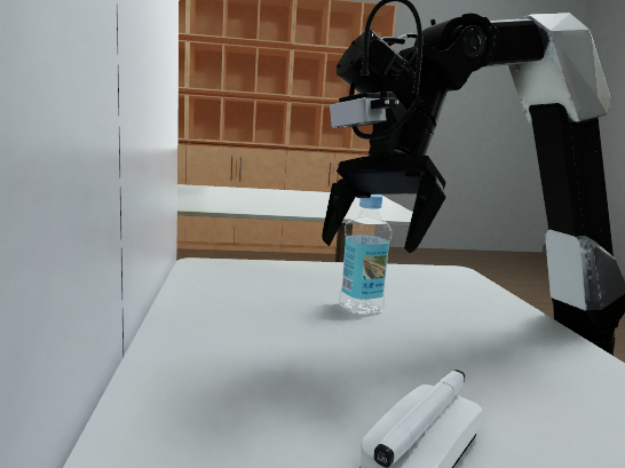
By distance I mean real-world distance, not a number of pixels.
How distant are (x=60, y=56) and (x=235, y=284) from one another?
49.8 cm

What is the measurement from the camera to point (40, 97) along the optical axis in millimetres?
276

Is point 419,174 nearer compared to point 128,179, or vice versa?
point 419,174

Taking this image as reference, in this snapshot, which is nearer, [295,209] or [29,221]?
[29,221]

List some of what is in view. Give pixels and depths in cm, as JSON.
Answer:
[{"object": "white marker pen", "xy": [437, 402], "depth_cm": 37.3}, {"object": "clear water bottle", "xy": [365, 290], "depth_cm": 65.5}]

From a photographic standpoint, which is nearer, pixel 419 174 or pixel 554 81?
pixel 419 174

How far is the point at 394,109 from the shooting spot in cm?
46.0

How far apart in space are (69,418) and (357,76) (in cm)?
40.5

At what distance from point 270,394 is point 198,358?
10.4cm

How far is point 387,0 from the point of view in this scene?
42.4 centimetres

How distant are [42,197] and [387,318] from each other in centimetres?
48.8

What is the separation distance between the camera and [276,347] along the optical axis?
0.54 meters

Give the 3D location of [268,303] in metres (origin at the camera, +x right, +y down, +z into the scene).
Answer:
(-0.067, 0.105, 0.679)

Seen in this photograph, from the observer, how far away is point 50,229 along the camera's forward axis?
299mm

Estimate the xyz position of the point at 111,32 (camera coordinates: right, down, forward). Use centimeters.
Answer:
(-18.7, -18.7, 41.2)

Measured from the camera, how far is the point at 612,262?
25.30 inches

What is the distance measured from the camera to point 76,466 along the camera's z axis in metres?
0.33

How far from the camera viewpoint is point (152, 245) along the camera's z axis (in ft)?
2.12
